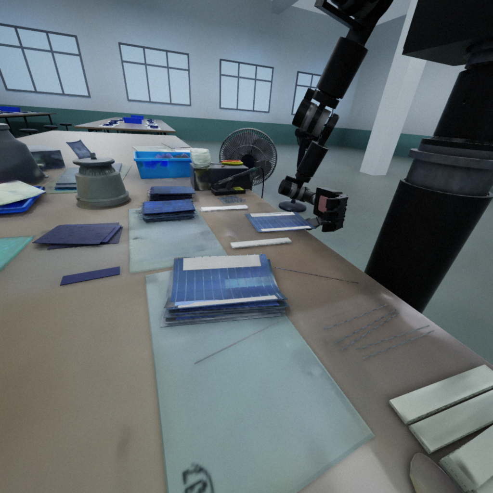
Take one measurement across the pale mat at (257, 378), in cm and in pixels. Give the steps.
Real size ~ 23.5 cm
Edge pixels: (156, 389), (327, 371)
Apparent size = sqrt((327 - 156)**2 + (389 - 371)**2) = 172 px
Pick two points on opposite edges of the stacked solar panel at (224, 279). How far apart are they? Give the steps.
Real size ~ 20.9 cm
Edge pixels: (172, 284), (271, 275)
Apparent size = sqrt((271 - 172)**2 + (284 - 275)**2) = 99 px
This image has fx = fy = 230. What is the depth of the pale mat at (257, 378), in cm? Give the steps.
Distance = focal length * real size / apparent size = 230 * 23.5 / 172 = 31.4 cm
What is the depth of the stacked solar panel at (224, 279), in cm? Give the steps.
Distance = focal length * real size / apparent size = 230 * 20.9 / 99 = 48.6 cm
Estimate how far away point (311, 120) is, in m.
0.860
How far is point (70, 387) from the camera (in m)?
0.291
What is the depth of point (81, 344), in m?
0.343
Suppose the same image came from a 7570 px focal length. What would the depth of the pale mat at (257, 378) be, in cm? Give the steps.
Distance = focal length * real size / apparent size = 7570 * 23.5 / 172 = 1034.3 cm
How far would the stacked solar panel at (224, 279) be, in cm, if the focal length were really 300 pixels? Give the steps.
Distance = focal length * real size / apparent size = 300 * 20.9 / 99 = 63.3 cm
